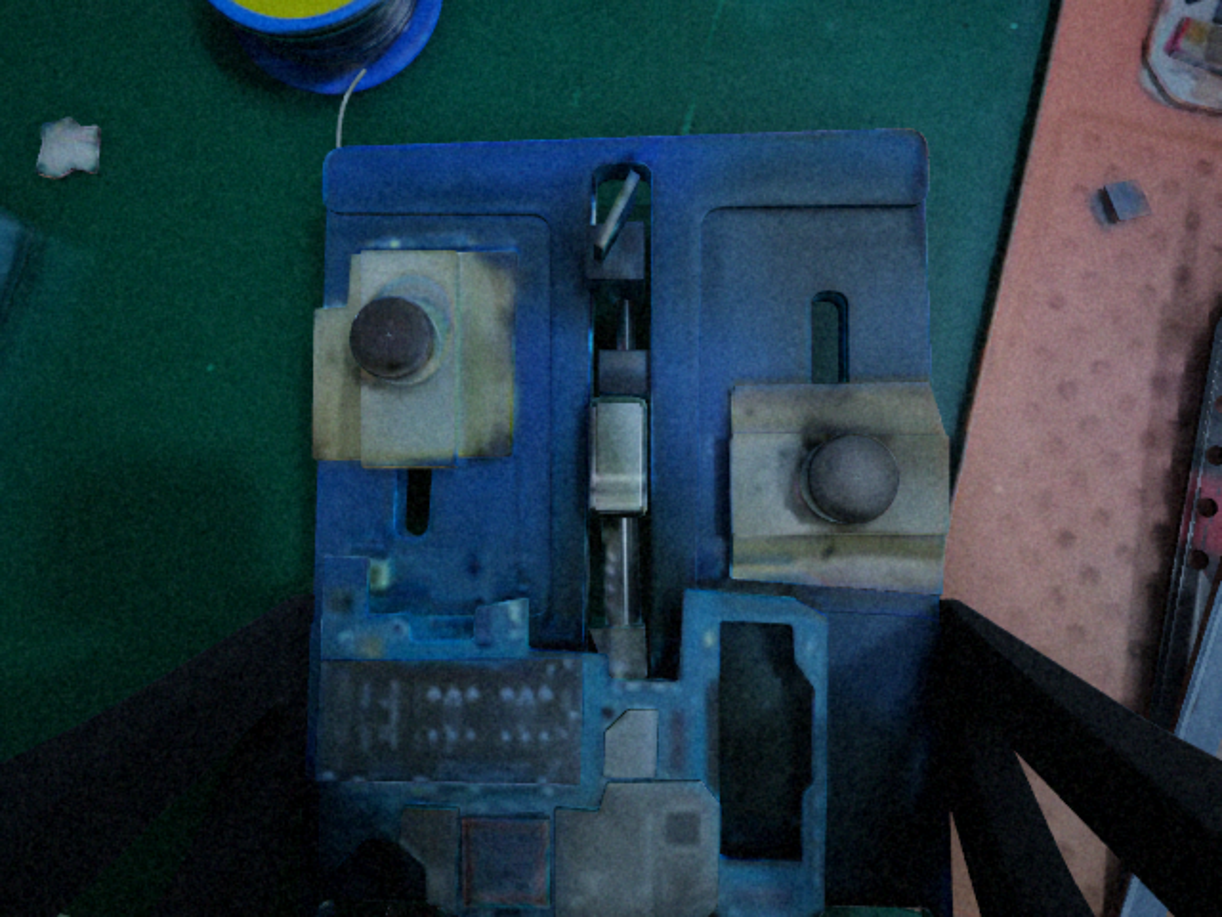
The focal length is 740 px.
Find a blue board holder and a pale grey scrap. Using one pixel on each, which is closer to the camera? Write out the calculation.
Blue board holder: pixel (442, 281), depth ≈ 10.5 cm
Pale grey scrap: pixel (60, 142), depth ≈ 13.6 cm
Depths: 10.5 < 13.6
Answer: blue board holder
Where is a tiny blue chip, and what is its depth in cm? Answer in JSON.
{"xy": [1125, 193], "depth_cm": 13.0}
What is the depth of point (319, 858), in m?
0.098
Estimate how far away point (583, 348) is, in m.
0.107
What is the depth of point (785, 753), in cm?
10.2
